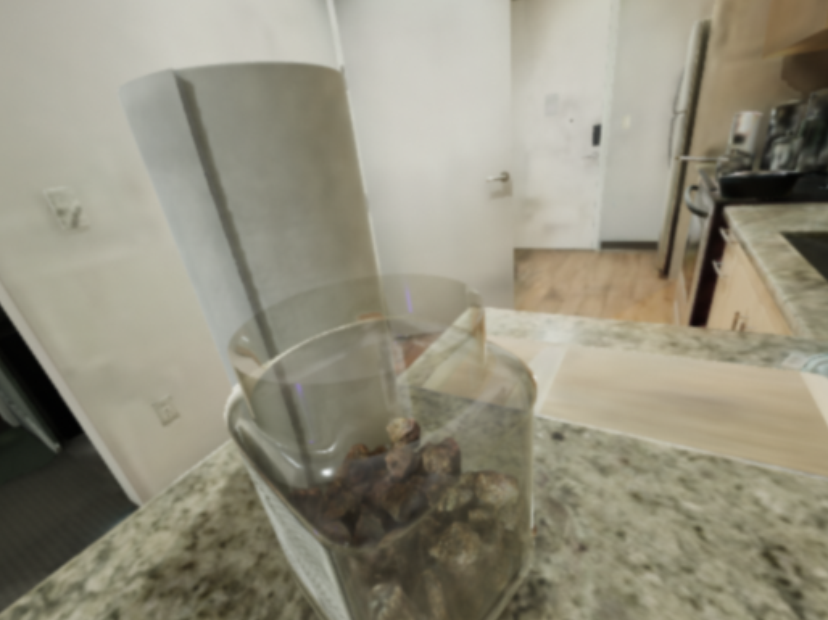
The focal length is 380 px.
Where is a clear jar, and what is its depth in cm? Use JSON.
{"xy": [398, 475], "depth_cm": 11.9}
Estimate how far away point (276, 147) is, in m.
0.207
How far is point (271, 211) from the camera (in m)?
0.218
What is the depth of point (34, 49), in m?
1.026
